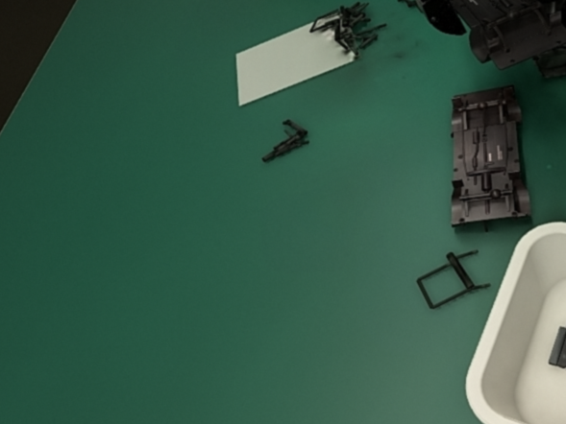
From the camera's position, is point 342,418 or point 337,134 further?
point 337,134

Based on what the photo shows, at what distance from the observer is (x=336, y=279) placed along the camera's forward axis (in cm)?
59.3

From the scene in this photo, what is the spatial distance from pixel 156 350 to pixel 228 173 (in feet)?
0.81

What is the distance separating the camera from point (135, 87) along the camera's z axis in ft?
3.32

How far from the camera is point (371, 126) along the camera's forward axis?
2.330 ft

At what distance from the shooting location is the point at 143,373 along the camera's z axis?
0.63 meters

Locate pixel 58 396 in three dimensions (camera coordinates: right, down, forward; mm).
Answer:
(-238, 202, 668)

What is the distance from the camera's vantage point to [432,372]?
19.12 inches

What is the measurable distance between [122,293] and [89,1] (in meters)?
0.84

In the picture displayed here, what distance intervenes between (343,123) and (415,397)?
0.38m

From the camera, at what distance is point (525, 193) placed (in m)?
0.54

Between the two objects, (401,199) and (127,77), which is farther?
(127,77)

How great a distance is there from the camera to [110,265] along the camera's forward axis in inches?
30.10

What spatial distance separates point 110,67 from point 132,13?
0.17 meters

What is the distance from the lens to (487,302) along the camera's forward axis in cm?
50.0

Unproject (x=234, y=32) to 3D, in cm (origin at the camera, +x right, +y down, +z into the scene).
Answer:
(-7.4, -30.1, 99.1)

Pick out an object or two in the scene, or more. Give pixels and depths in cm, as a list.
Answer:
- white card [301,46]: 87.9 cm

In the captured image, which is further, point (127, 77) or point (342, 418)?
point (127, 77)
